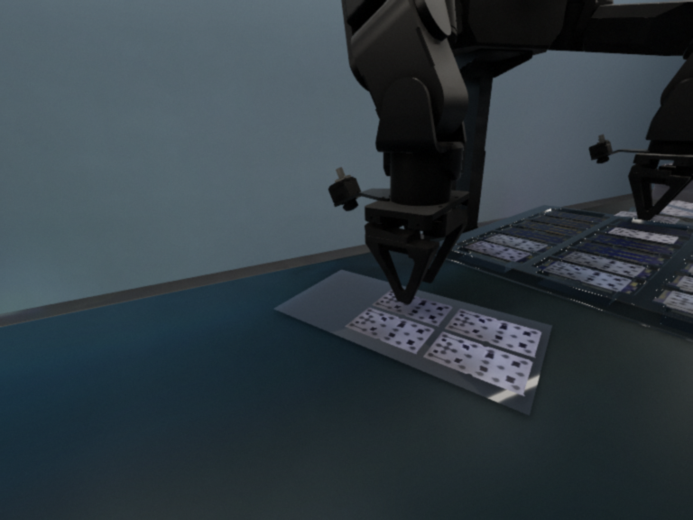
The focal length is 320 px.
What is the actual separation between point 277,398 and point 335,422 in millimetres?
51

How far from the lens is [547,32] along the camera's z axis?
27.98 inches

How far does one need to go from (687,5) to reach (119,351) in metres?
1.055

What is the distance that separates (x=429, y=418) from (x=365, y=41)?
0.292 m

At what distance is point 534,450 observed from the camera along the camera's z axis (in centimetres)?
19.4

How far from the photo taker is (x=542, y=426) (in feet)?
0.688

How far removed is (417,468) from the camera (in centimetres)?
18.8

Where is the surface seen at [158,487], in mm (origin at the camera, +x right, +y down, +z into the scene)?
(-109, 132, 184)

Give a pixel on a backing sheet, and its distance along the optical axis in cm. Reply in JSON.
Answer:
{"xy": [351, 289], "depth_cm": 39.3}

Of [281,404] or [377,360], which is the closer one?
[281,404]

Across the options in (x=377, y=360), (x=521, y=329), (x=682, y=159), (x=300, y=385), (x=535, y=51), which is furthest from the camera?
(x=535, y=51)

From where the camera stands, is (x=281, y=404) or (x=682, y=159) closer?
(x=281, y=404)

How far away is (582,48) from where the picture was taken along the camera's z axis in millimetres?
752

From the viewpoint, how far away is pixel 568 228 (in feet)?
1.791

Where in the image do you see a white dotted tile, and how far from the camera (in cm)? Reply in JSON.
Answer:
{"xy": [483, 247], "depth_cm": 47.6}

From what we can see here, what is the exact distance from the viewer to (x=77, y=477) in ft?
0.630

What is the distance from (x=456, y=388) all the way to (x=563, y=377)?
0.086 m

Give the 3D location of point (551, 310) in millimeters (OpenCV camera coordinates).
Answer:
(218, 53, 338)

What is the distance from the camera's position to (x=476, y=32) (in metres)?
0.655
